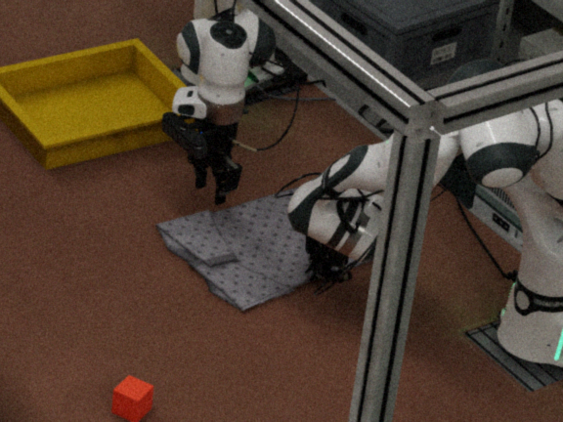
Next: the orange-red block at [130, 391] or the tub at [82, 103], which is closer to the camera?
That would be the orange-red block.
The spot at pixel [135, 96] is how far from the camera?
Looks like 4.78 m.
How far away from the viewer does the cables at [458, 203] sit?
I'd estimate 4.56 m.
How far is the cables at [458, 203] located from the orange-red block at [130, 391]?
About 0.96 m, straight-line.
Going by depth from the camera, is the spot at pixel [188, 72] the nearer one relative to the spot at pixel [422, 351]?
Nope
